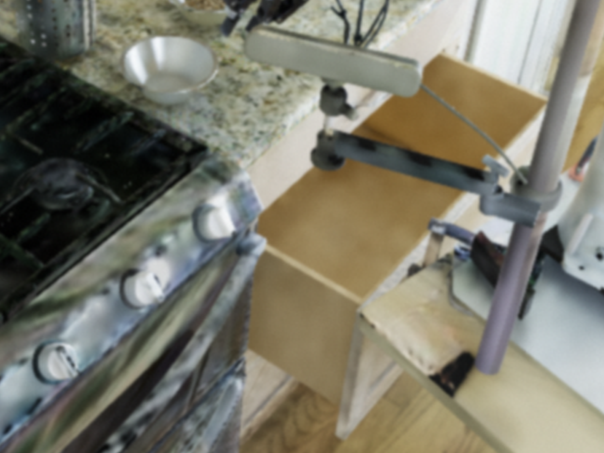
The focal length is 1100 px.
> Report the depth value at the silver metal bowl near [156, 63]. (Unit: metres)
Approx. 1.59 meters
> Please tell me the depth of point [289, 217] as seen from the camera. (Unit: metres)
Approx. 2.04 meters
> Straight-line distance, point [83, 445] to the silver metal bowl near [156, 63], in metres?
Approx. 0.57 meters
> Range to point [190, 311], in metres?
Approx. 1.44 meters
> Using depth, how far is point [494, 327] from point [190, 311], in metres?
Approx. 0.39 meters
> What distance separates point [120, 13] from the camera, in metres?
Approx. 1.70 meters
